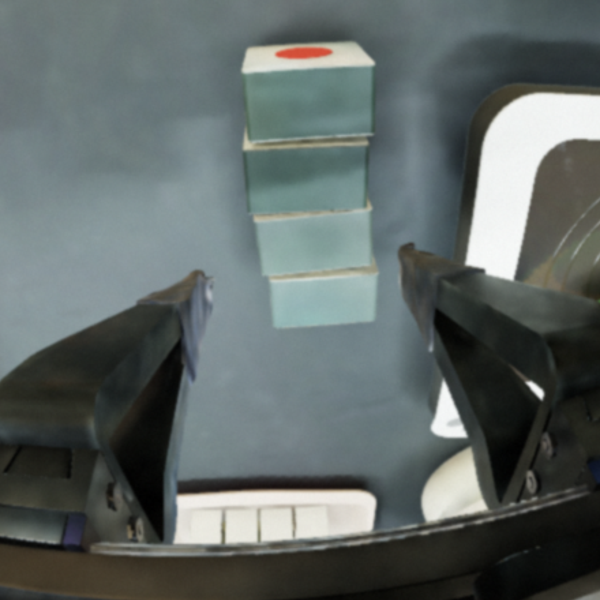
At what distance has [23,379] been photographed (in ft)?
0.250

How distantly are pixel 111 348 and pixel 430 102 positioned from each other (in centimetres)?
13.6

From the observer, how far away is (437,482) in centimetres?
29.4

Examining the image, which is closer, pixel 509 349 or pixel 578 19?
pixel 509 349

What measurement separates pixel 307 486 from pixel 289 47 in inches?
10.10

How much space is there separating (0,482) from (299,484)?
0.262 m

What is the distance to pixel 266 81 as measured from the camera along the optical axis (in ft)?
0.409

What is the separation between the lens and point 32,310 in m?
0.214

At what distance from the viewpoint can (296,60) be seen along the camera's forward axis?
0.129m

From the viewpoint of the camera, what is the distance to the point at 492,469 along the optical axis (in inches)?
4.12

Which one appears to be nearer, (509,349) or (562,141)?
(509,349)

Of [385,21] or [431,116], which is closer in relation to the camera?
[385,21]

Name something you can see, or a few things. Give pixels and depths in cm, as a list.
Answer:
- green block (317,239): 15.6 cm

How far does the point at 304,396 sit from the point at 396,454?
0.265 feet

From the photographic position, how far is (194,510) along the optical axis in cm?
31.8

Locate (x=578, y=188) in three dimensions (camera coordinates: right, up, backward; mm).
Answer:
(94, 36, -152)

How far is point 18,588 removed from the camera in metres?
0.055

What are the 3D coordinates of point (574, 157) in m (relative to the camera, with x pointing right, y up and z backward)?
(0.090, 0.044, -0.145)
